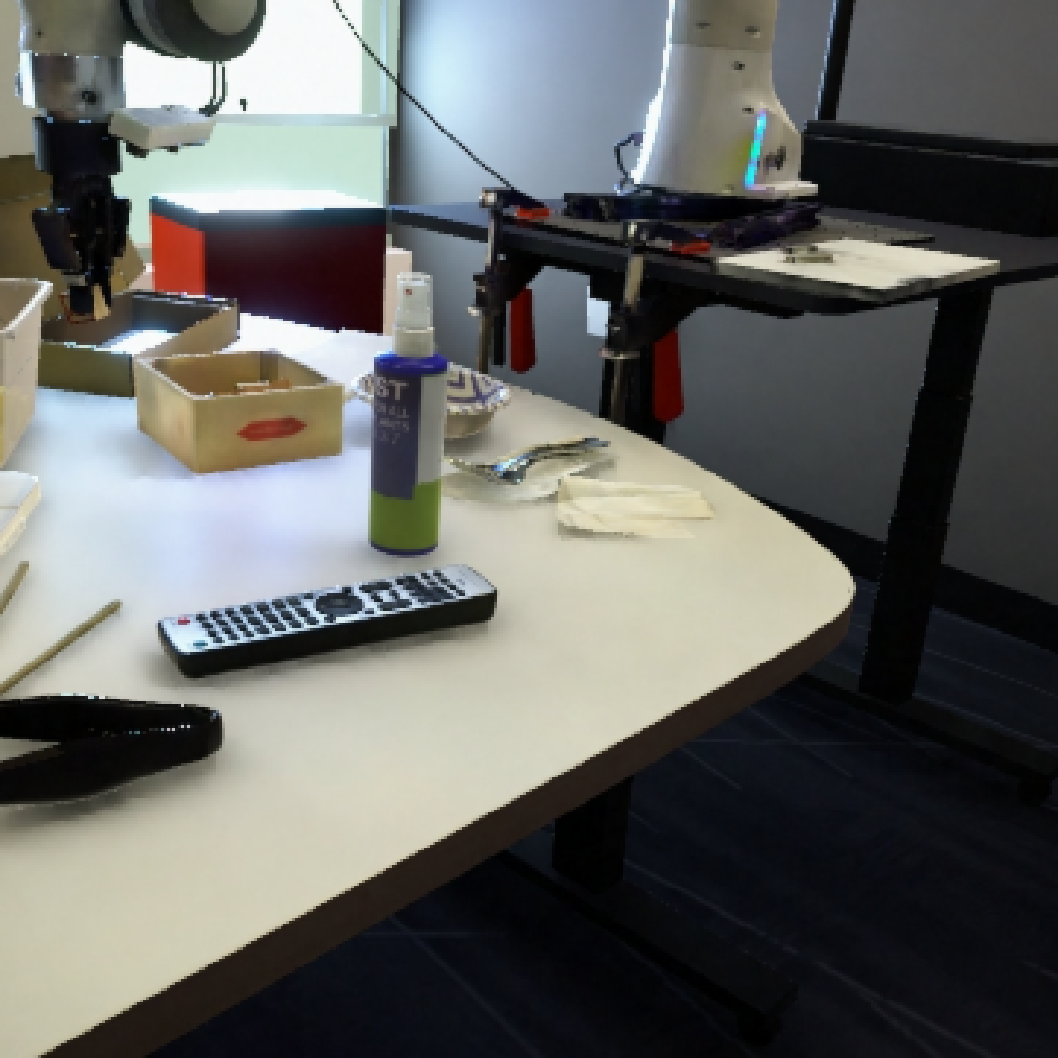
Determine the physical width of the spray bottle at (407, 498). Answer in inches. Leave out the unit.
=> 1.9
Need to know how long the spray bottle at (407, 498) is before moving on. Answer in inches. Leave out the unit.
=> 6.2
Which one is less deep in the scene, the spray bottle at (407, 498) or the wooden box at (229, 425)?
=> spray bottle
